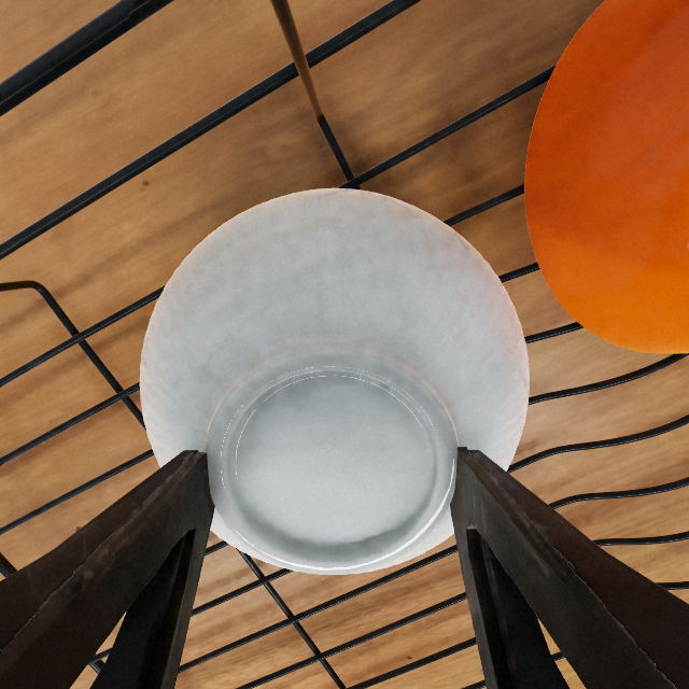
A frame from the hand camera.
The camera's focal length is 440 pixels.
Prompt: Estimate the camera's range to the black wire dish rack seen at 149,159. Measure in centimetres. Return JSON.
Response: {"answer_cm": 11.4}

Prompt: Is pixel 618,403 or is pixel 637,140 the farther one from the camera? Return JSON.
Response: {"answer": "pixel 618,403"}

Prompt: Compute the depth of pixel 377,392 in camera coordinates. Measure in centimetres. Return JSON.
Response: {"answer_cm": 8.9}

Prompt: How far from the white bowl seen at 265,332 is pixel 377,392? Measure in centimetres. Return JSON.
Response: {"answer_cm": 2.6}

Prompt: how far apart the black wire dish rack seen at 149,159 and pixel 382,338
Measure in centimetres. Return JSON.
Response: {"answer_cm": 7.9}

